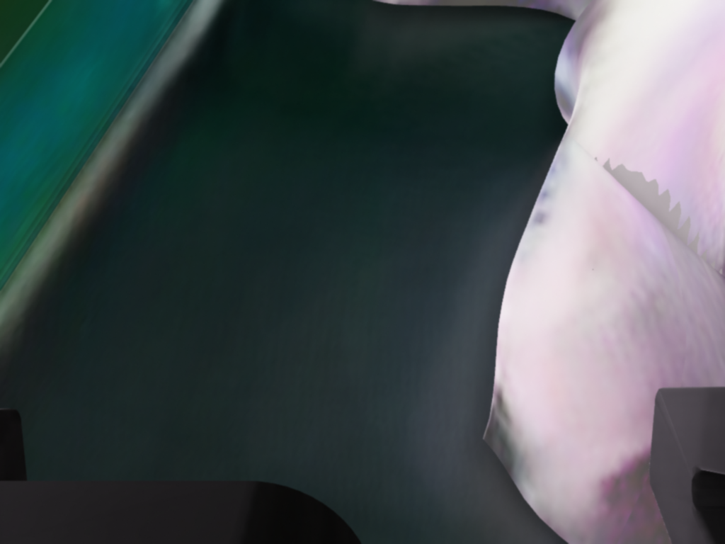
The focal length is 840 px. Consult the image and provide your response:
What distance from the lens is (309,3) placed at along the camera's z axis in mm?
315

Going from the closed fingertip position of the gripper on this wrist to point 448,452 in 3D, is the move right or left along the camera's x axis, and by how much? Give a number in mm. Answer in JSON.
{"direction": "right", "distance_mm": 28}

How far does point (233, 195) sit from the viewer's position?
27.6 centimetres

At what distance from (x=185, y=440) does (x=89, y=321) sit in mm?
49

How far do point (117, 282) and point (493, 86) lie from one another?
14.7 cm

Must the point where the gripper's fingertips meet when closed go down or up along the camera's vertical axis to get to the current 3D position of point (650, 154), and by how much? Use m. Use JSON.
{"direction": "up", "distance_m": 0.055}

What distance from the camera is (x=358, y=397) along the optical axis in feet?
0.810

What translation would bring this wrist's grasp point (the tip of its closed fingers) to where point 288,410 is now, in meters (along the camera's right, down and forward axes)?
(-0.018, 0.016, 0.126)

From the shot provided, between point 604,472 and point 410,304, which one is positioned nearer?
point 604,472

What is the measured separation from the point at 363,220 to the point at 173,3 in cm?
11.3

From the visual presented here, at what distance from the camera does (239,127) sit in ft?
0.947

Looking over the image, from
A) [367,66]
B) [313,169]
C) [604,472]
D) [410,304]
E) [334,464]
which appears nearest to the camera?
[604,472]

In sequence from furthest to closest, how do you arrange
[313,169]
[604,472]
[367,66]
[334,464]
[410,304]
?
[367,66] > [313,169] > [410,304] > [334,464] > [604,472]

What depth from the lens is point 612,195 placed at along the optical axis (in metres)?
0.215

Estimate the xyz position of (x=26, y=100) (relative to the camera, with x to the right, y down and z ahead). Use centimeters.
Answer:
(-11.5, -5.8, 28.7)

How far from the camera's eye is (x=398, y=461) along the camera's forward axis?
239mm

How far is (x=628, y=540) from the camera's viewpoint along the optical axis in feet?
0.669

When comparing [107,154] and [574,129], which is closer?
[574,129]

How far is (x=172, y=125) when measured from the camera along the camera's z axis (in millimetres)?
288

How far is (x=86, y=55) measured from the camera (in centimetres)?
29.7

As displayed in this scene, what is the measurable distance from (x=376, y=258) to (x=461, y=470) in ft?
0.235

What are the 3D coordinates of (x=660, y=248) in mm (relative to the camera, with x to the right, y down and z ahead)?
(77, -6, 217)

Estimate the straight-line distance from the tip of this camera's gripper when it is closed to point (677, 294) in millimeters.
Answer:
124

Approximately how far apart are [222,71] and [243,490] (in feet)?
0.909

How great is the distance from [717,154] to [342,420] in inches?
5.09

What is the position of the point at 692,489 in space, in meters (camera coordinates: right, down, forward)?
(0.041, 0.027, 0.104)

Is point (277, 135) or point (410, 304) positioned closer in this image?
point (410, 304)
